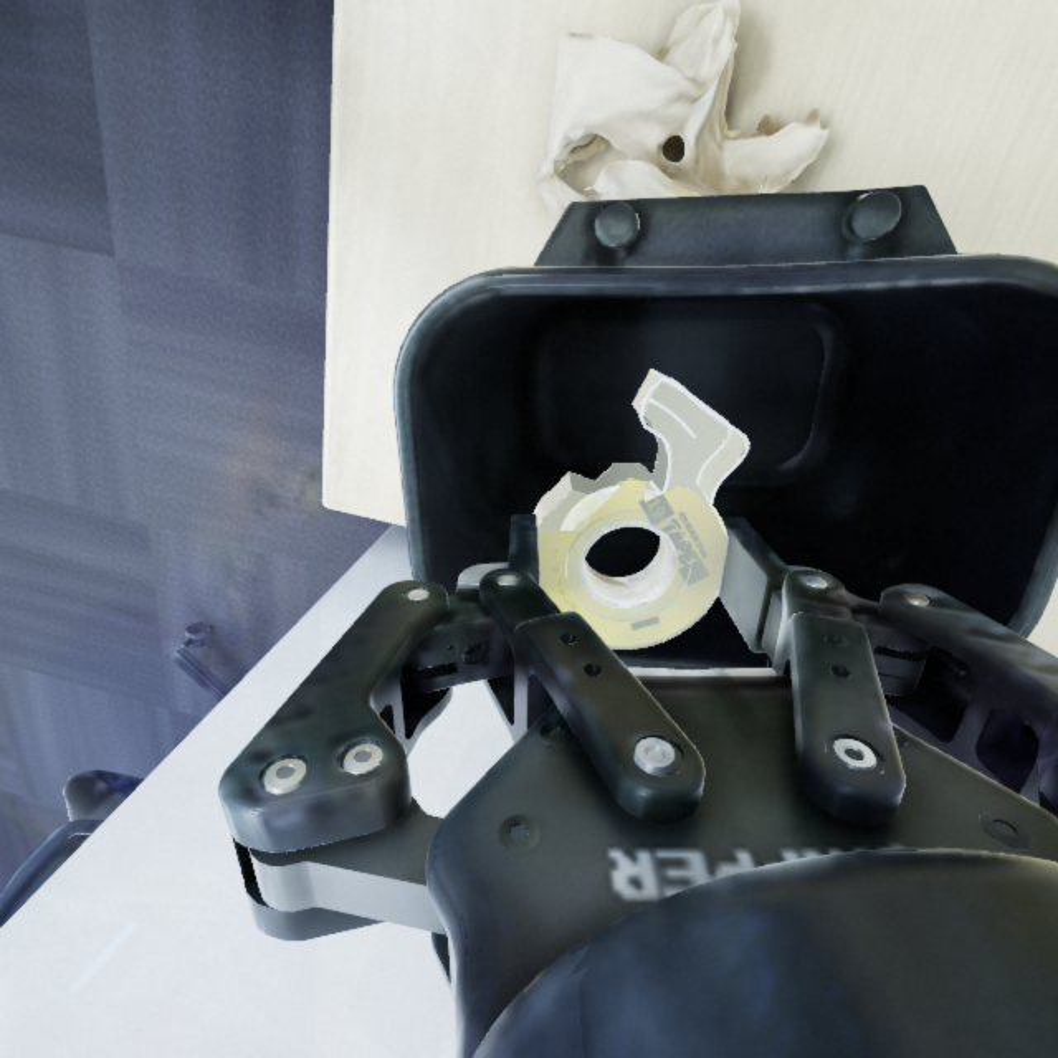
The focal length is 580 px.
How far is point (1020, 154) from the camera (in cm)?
25.3
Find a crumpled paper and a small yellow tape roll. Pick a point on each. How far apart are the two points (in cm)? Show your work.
Crumpled paper: at (691, 63), depth ≈ 22.7 cm
Small yellow tape roll: at (657, 503), depth ≈ 15.4 cm
Difference in the image plane ≈ 17.7 cm
Depth difference = 22.7 - 15.4 = 7.3 cm
Distance = √(difference in the image plane² + depth difference²) = √(17.7² + 7.3²) = 19.1 cm
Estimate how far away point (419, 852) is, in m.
0.08
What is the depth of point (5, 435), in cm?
141.6
